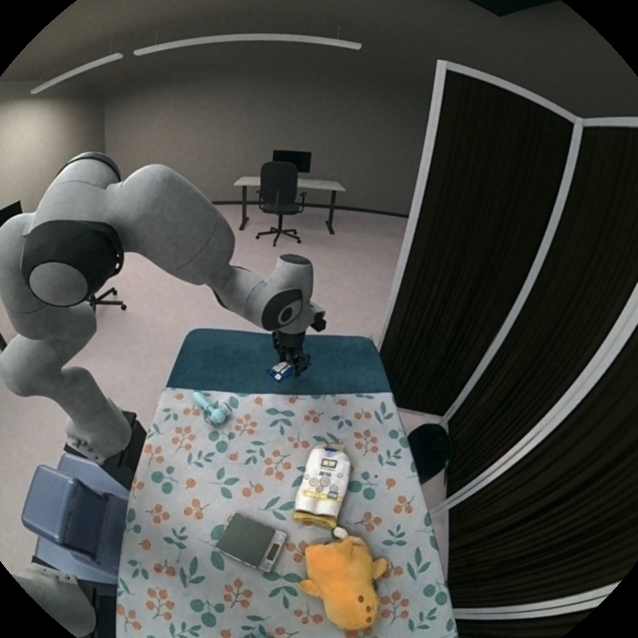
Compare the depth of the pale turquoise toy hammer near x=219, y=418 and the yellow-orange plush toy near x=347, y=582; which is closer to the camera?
yellow-orange plush toy

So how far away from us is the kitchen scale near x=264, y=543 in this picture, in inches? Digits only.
16.8

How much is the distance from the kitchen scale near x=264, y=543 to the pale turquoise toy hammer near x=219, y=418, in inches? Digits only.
13.2

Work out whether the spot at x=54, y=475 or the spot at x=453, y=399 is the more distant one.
spot at x=453, y=399

